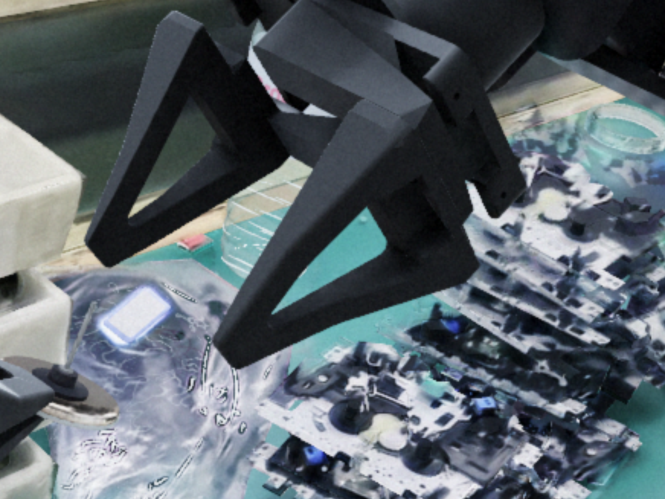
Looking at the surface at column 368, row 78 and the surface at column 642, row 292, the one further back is the surface at column 642, row 292.
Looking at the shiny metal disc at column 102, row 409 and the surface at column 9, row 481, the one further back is the surface at column 9, row 481.
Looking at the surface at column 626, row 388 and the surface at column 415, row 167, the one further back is the surface at column 626, row 388.
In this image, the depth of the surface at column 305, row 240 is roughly 36.3 cm.
